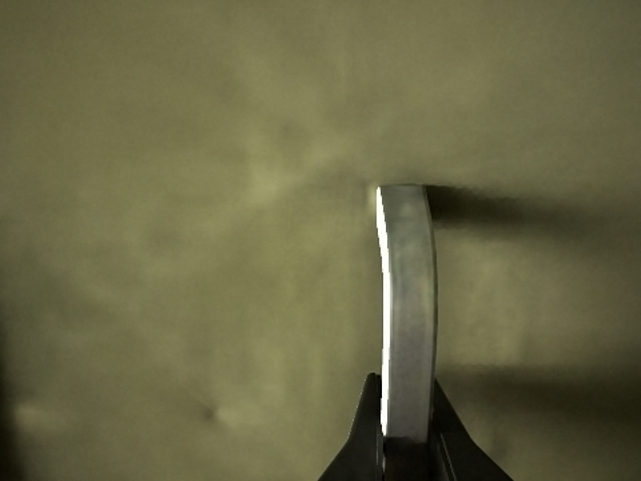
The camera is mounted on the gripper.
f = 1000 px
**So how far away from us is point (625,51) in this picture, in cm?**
18.8 centimetres

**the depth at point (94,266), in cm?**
20.8 centimetres

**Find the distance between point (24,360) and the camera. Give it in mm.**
219 millimetres

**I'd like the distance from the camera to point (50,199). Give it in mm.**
200 millimetres

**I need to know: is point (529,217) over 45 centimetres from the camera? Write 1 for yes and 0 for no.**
0

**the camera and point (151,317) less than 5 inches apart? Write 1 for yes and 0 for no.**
0

